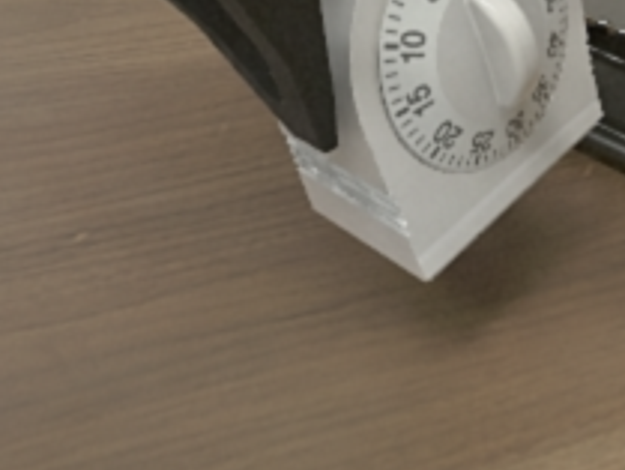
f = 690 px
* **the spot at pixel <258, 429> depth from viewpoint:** 233 millimetres
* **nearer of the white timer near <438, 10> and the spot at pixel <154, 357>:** the white timer near <438, 10>
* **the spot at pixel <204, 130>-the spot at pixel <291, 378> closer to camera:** the spot at pixel <291, 378>
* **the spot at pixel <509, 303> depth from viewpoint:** 244 millimetres
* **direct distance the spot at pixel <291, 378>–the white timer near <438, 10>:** 139 millimetres
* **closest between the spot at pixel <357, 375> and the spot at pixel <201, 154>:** the spot at pixel <357, 375>
